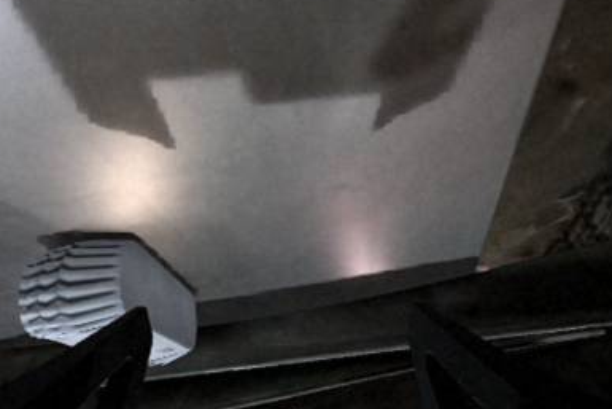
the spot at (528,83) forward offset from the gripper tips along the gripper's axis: 6 centimeters
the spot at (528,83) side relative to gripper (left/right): Right
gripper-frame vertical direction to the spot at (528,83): Up
